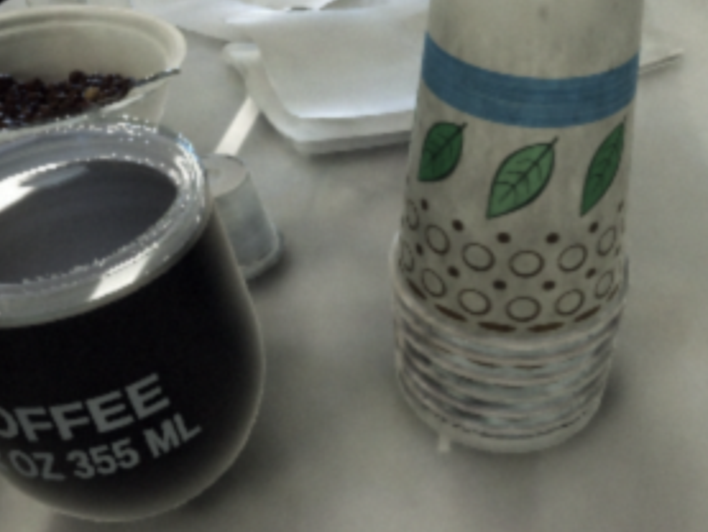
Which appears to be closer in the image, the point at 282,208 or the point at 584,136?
the point at 584,136

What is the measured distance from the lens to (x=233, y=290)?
0.751 ft

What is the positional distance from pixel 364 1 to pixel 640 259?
0.372 meters

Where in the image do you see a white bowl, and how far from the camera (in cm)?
(31,47), 46.7 cm

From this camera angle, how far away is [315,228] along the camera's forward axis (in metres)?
0.376

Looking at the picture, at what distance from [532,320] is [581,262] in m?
0.025

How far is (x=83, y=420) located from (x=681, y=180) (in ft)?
1.074

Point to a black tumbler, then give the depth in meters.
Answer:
(131, 433), 0.214 meters

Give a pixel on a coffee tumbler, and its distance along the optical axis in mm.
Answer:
[26, 264], 201 mm

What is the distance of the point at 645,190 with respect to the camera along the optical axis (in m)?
0.378

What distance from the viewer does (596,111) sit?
0.181 meters

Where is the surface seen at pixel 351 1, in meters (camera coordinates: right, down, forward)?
(0.000, -0.229, 0.601)

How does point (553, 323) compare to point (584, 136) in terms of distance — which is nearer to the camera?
point (584, 136)

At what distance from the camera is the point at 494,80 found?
179 mm

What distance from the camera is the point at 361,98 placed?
446 millimetres

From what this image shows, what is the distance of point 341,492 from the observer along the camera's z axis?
0.867ft

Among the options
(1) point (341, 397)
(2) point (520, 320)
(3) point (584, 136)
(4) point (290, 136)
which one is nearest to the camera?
(3) point (584, 136)

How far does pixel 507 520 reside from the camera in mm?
248

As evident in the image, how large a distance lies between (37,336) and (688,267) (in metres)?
0.281

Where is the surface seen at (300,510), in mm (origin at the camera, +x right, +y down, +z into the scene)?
(-16, 85, 261)
